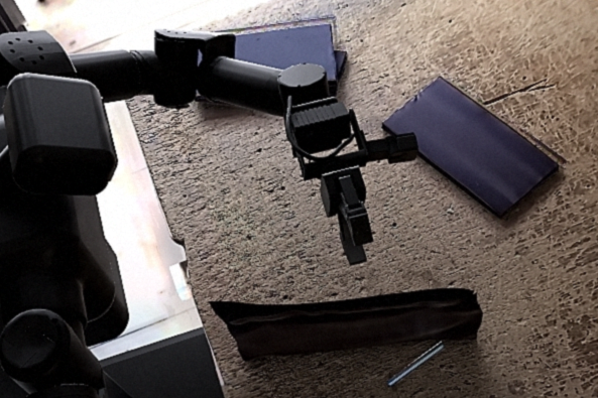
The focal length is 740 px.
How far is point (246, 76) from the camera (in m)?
1.21
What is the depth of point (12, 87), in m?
0.86
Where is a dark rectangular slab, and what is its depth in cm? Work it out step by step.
Location: (474, 150)
Edges: (410, 99), (531, 193)
Span in pixels = √((531 - 410)² + (193 - 99)²) = 153 px
Real span ≈ 31.8 cm
Distance = focal length · real span / span in pixels = 740 · 31.8 / 153 = 153.8 cm
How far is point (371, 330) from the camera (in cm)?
126.7
